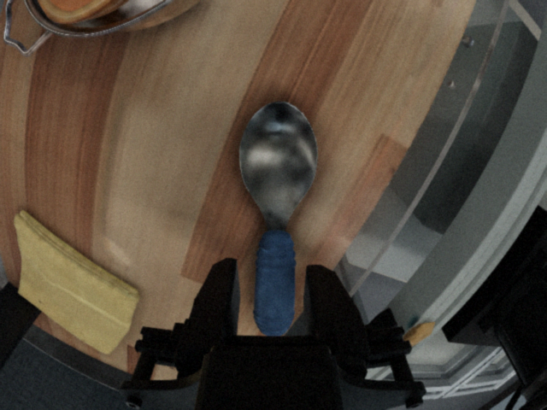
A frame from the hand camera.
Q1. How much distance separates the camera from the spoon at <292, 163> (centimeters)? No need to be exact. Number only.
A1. 11

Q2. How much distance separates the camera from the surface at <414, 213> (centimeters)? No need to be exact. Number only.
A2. 37

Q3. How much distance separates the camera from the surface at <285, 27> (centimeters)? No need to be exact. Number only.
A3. 9

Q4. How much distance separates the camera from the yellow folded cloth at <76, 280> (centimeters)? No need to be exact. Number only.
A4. 14

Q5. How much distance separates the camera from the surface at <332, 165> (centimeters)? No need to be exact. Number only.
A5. 12

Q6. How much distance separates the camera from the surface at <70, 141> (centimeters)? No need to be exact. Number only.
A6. 11

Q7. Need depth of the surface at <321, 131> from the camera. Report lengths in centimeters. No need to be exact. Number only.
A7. 11

